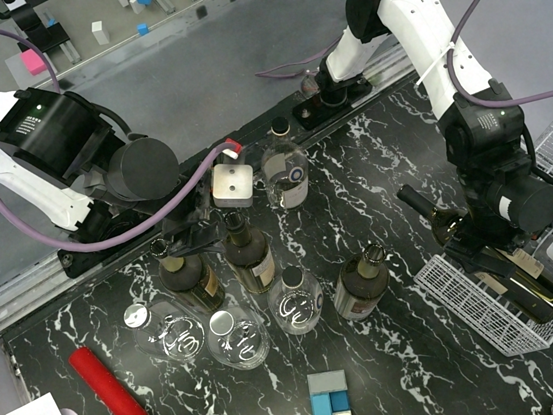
Question: Which is closest to the camera between the white wire wine rack at pixel (510,353) and point (207,3)?
Answer: It's the white wire wine rack at pixel (510,353).

Question: Tell me how far into the scene point (0,259) sits, measured from the camera.
Answer: It's about 88.4 cm away.

Question: Find out if the dark wine bottle at pixel (256,262) is farther than 27 cm from the camera
Answer: yes

